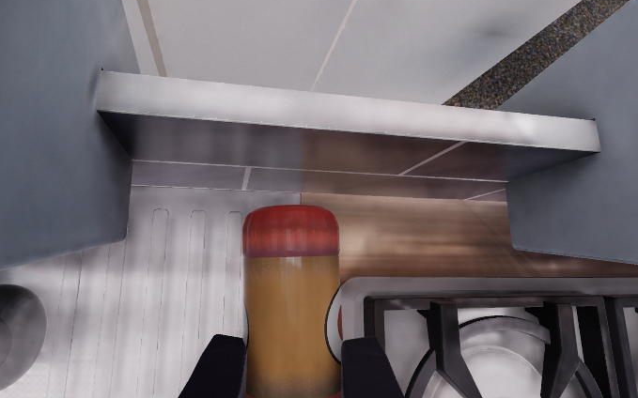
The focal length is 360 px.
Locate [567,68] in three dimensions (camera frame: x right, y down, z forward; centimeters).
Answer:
(9.2, -4.9, 13.7)

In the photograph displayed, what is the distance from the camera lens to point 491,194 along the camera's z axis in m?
0.204

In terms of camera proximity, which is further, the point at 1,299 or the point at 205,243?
the point at 205,243

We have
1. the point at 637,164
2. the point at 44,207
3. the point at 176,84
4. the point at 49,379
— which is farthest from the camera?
the point at 49,379

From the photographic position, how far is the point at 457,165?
0.144 metres

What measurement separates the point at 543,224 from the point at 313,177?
9.6cm

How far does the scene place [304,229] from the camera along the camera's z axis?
0.108 metres

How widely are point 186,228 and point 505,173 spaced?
0.494 ft

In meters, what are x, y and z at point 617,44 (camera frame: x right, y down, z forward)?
(0.096, -0.050, 0.119)

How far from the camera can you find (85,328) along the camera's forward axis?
160mm

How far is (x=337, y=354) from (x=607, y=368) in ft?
0.564

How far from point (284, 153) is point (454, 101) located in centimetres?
85.9

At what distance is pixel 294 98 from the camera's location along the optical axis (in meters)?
0.101

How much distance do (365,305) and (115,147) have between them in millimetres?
132

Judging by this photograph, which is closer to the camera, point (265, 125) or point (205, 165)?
point (265, 125)

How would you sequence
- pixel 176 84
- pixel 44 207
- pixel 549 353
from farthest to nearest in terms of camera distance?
pixel 549 353 > pixel 176 84 > pixel 44 207

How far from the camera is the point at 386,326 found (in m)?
0.183

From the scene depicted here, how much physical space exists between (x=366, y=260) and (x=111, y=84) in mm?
150

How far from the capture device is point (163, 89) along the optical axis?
0.303 feet

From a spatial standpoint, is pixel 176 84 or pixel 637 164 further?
pixel 637 164

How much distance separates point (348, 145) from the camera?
117mm

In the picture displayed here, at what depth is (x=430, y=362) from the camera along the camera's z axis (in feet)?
0.560

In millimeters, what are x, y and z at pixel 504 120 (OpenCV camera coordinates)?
(59, -26, 118)
